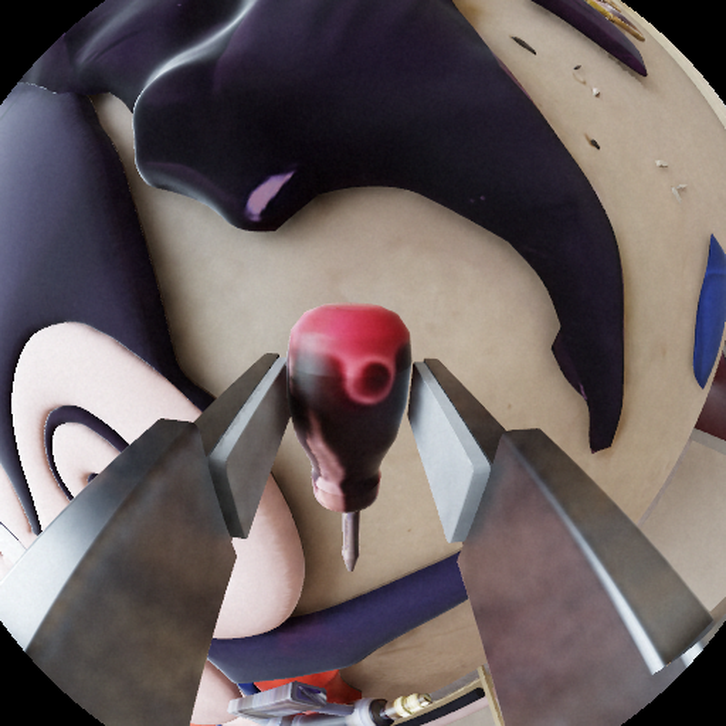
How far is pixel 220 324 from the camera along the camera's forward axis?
0.15 metres

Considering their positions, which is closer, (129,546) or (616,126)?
(129,546)

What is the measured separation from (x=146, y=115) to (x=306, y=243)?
10.6cm

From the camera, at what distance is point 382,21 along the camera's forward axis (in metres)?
0.08

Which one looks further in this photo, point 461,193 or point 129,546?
point 461,193

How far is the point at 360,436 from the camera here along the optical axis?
71 mm

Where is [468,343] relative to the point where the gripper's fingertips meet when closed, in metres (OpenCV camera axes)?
(0.059, -0.017, 0.067)

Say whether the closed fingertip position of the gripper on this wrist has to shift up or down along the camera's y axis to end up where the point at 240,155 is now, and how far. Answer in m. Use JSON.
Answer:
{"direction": "up", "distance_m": 0.098}

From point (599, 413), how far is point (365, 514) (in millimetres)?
159

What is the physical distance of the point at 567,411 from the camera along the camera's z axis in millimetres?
163

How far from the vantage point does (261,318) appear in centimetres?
14.9

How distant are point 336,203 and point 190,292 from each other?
0.300ft

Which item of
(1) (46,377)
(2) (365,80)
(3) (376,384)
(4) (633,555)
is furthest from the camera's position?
(1) (46,377)

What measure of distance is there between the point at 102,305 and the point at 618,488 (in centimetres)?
38.0

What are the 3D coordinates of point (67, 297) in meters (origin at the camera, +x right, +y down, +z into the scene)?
(-0.174, -0.039, 0.118)

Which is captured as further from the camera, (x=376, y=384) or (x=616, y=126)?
(x=616, y=126)

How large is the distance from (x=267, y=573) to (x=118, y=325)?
162 millimetres

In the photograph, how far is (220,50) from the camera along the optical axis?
83 mm

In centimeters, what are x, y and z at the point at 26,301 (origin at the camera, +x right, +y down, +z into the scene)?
(-23.0, -4.2, 11.4)

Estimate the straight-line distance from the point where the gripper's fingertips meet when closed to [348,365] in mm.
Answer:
23

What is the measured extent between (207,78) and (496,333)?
0.19 m

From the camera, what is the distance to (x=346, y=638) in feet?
0.51

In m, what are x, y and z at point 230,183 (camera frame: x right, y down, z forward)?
(-0.058, -0.079, 0.110)

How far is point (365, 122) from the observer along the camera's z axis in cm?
10.8

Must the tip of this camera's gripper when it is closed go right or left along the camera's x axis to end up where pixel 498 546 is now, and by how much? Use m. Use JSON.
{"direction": "right", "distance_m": 0.022}

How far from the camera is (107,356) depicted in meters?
0.13

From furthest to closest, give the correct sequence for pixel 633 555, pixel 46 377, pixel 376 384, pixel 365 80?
pixel 46 377, pixel 365 80, pixel 376 384, pixel 633 555
